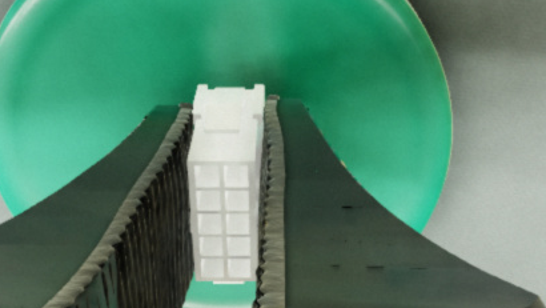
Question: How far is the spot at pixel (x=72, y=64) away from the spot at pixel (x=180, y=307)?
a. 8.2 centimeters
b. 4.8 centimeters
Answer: b.

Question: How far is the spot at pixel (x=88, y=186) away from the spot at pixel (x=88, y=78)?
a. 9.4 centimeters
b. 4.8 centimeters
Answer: b.

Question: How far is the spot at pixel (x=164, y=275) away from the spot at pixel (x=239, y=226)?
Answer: 1.8 centimeters.

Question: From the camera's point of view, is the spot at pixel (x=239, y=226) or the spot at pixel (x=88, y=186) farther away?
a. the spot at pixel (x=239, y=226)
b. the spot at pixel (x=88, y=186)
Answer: a.

